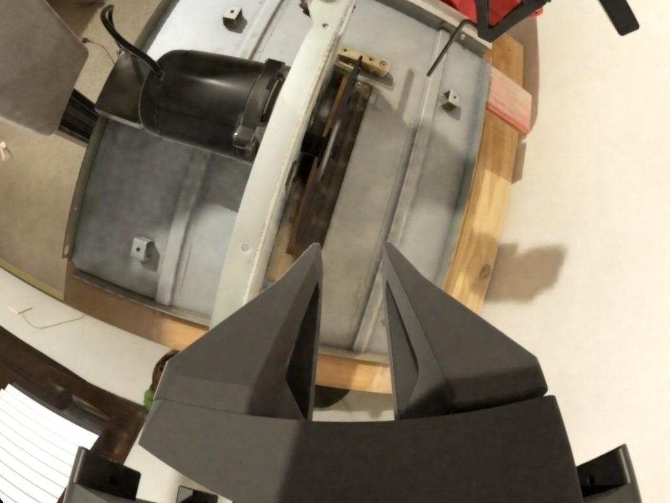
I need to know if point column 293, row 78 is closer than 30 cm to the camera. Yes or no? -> Yes
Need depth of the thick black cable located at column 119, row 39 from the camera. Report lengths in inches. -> About 7.4 in
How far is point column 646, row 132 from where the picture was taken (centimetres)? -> About 28.9 cm
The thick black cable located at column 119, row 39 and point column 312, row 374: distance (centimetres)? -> About 33.7 cm
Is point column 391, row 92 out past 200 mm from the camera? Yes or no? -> Yes
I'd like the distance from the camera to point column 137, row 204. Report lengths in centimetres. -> About 34.4 cm
